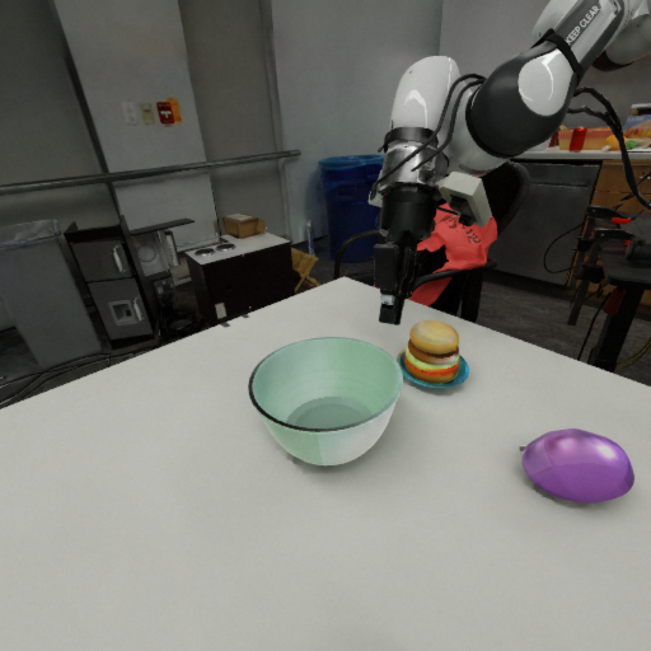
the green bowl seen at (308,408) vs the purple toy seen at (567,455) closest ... the purple toy
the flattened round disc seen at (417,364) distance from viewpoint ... 18.3 inches
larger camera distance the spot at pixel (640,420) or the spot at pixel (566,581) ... the spot at pixel (640,420)
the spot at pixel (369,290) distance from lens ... 29.7 inches
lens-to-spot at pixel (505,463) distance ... 14.3 inches
